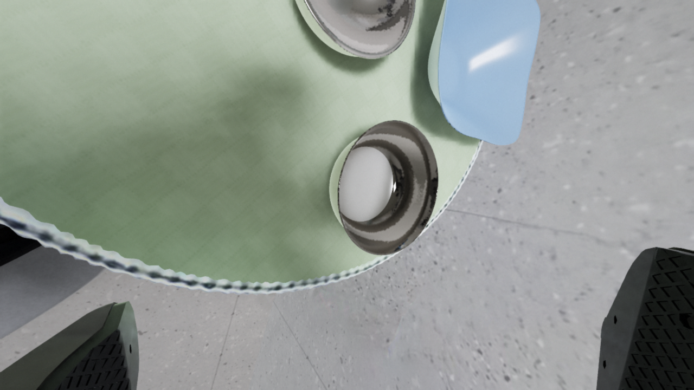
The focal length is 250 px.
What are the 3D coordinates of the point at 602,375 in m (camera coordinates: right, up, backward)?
(0.066, -0.047, -0.064)

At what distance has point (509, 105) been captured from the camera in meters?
0.336

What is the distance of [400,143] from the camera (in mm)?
265

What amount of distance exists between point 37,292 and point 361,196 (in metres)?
0.800

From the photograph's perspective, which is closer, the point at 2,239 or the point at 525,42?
the point at 525,42

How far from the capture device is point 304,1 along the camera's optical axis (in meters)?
0.171

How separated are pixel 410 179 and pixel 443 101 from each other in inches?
4.99

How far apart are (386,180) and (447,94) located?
156mm

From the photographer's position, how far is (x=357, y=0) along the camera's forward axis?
22.9cm

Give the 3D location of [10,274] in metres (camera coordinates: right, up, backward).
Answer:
(-0.715, -0.169, -0.522)

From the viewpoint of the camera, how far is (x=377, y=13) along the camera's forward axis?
0.763ft

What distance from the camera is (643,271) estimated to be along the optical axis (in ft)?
0.169

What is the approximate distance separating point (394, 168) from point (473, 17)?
21.5cm

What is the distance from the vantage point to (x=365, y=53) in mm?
203

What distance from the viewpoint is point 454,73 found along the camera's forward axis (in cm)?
33.7

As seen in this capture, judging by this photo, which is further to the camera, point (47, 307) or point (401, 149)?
point (47, 307)

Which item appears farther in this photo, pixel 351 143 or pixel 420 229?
pixel 420 229
